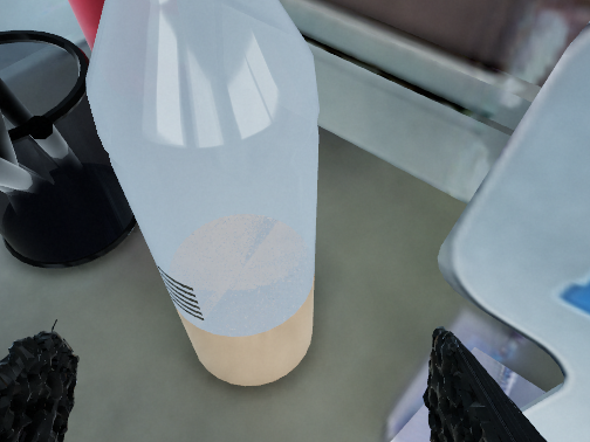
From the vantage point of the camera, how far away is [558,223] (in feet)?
0.426

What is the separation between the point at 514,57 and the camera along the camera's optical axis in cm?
17.7

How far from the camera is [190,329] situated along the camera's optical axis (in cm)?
20.7

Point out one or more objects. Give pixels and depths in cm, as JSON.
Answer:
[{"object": "translucent bottle", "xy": [241, 151], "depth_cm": 12.0}]

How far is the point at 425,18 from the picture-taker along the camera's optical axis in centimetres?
19.0

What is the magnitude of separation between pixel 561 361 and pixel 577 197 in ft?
0.237

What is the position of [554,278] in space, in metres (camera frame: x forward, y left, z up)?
(0.143, -0.078, -0.018)

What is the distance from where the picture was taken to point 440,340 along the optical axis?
9.5 centimetres

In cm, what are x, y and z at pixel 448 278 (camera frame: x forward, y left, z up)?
(17.6, -5.6, -2.2)

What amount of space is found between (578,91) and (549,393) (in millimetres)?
127

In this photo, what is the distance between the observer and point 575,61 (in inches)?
4.05

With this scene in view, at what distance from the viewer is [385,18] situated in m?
0.202

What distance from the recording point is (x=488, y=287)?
164mm

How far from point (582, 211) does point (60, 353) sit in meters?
0.128
